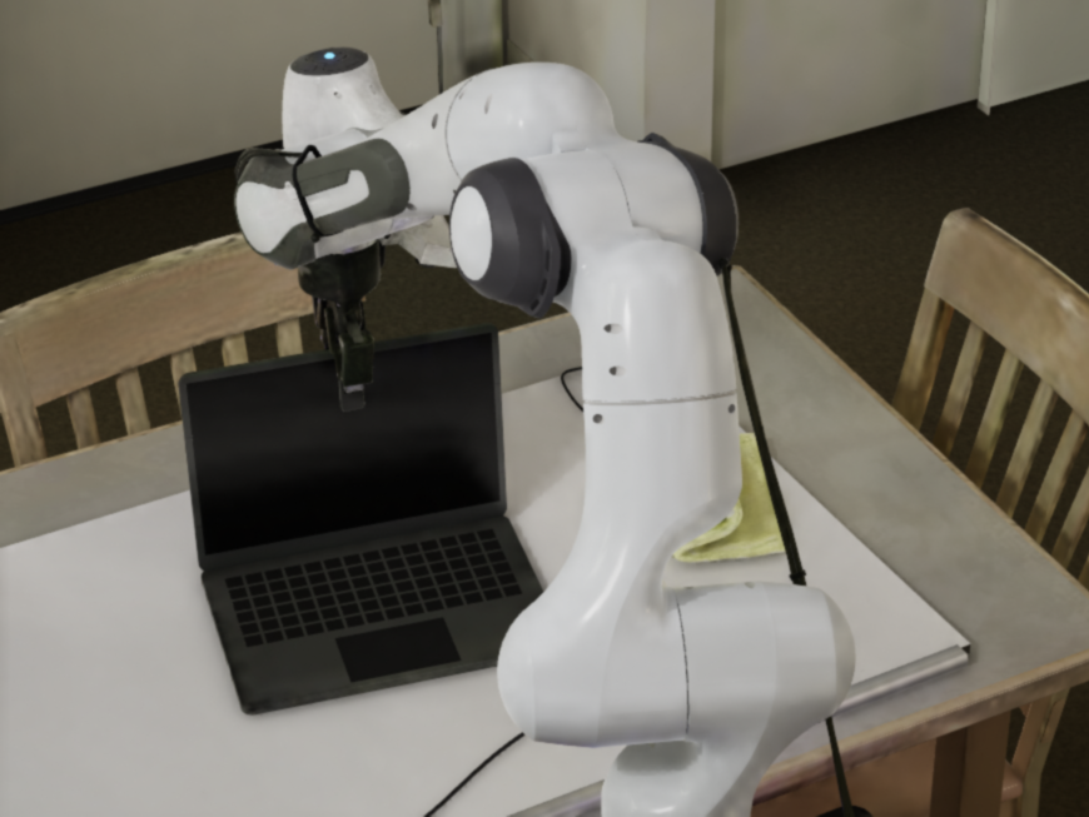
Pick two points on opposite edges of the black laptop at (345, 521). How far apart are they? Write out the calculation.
Physical size ≈ 30.7 cm
Edge pixels: (196, 547), (506, 494)
Size in pixels = √((506 − 196)² + (547 − 494)²) = 314 px
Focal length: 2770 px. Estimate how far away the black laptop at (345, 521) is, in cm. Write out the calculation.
Distance from the camera = focal length × physical size / size in pixels = 2770 × 30.7 / 314 = 270.8 cm
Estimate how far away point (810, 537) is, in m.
2.73
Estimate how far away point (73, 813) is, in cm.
238.8
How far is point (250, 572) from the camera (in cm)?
265.7
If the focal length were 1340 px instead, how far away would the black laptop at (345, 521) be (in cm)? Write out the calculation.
Distance from the camera = focal length × physical size / size in pixels = 1340 × 30.7 / 314 = 131.0 cm
